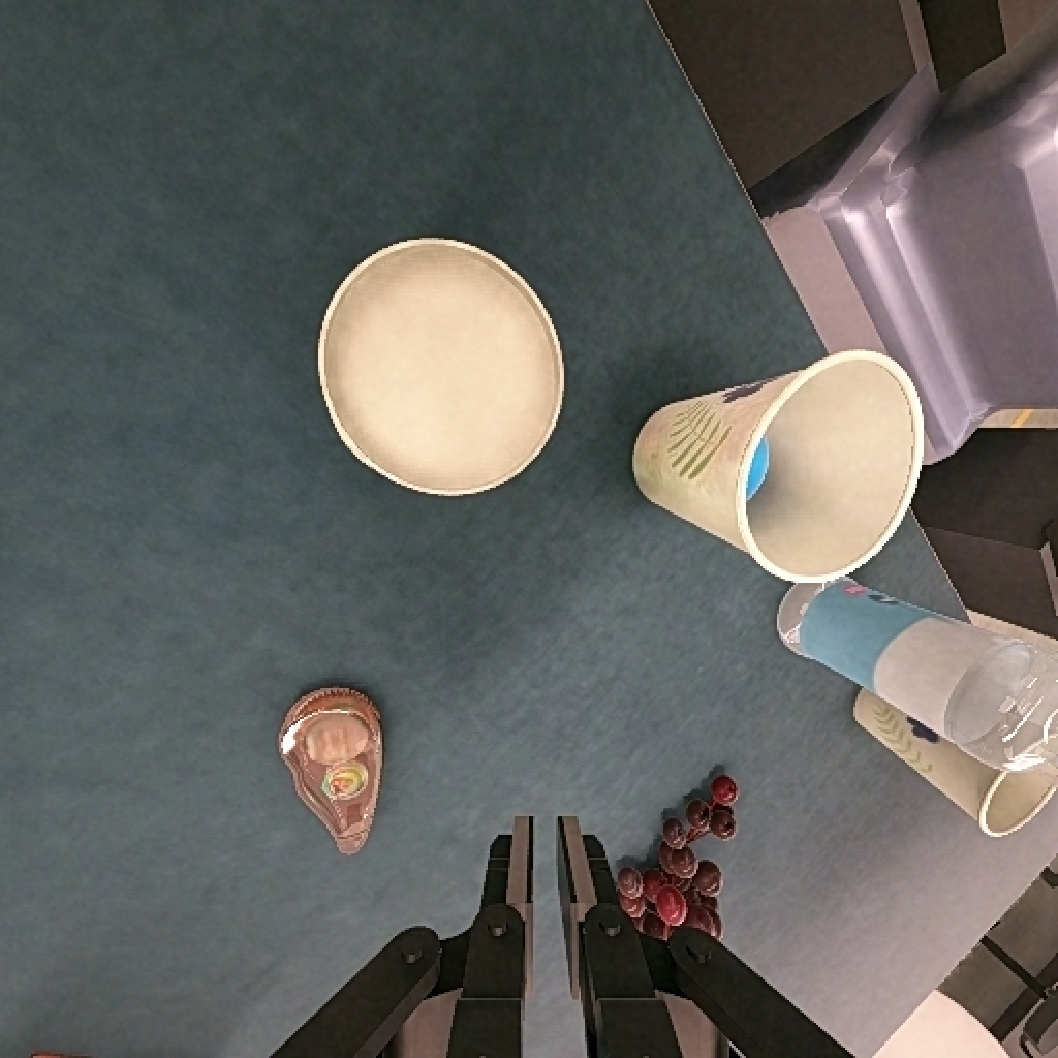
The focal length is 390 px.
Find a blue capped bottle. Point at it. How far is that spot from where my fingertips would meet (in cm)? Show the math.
Where the fingertips would meet: pixel (546, 859), depth ≈ 12.8 cm
Blue capped bottle: pixel (974, 672), depth ≈ 16.7 cm
Forward = object depth - fingertip depth = 16.7 - 12.8 = 3.9 cm
Right of the fingertips ≈ 18.3 cm
Down from the fingertips ≈ -4.7 cm
Total distance = √(forward² + right² + down²) = √(3.9² + 18.3² + (-4.7)²) = 19.3 cm
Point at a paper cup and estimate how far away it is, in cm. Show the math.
Position in the image: (468, 331)
Edge pixels: (326, 404), (553, 329)
Size in pixels = √((553 - 326)² + (404 - 329)²) = 239 px
Physical size ≈ 5.5 cm
Depth = focal length × physical size / size in pixels = 390 × 5.5 / 239 = 9.0 cm
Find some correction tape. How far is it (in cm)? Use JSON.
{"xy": [327, 724], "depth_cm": 17.1}
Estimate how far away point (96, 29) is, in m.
0.113
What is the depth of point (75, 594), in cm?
14.6
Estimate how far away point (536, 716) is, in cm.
22.1
